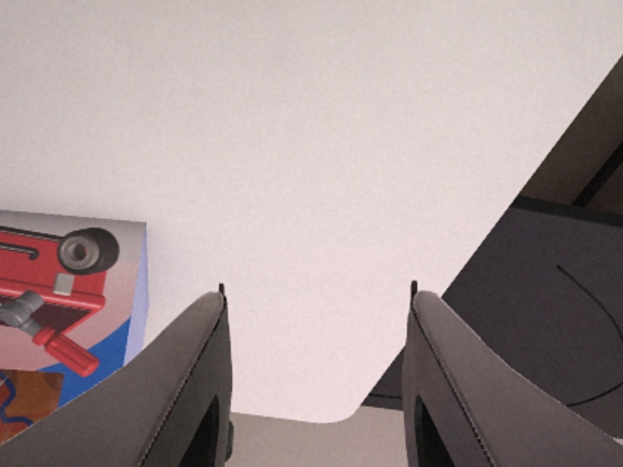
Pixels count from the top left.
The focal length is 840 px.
Who is nearer to the camera, the point at (113, 436) or the point at (531, 281)?
the point at (113, 436)
Who is nearer to the camera, the point at (524, 285) or the point at (85, 294)?
the point at (85, 294)
Who is nearer to the camera, the point at (458, 383) or the point at (616, 92)?
the point at (458, 383)
